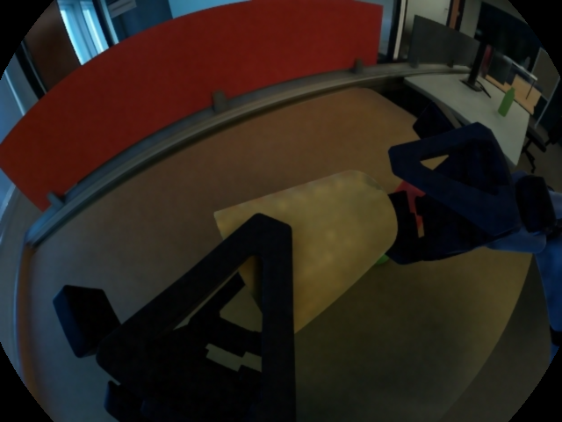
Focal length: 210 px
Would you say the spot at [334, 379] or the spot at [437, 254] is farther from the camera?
The spot at [334, 379]

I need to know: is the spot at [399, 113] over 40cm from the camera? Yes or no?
Yes

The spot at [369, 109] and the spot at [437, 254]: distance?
68.6cm

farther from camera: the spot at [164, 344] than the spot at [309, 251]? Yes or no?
No

